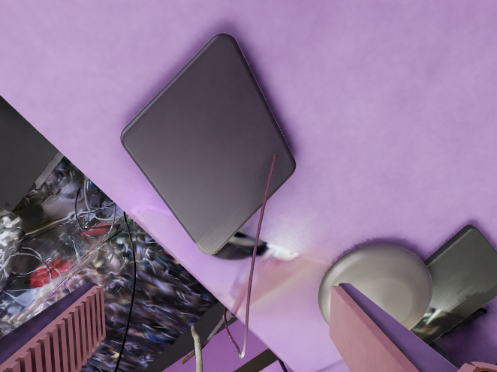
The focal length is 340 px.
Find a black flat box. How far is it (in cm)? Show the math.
Location: (203, 112)
Edge pixels: (161, 199), (263, 95)
Apparent size = √((263 − 161)² + (199 − 95)²) = 146 px
True size ≈ 8.1 cm
Distance = focal length × true size / apparent size = 340 × 8.1 / 146 = 18.9 cm
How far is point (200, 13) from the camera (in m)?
0.175
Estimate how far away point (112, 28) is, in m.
0.174
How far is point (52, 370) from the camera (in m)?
0.089
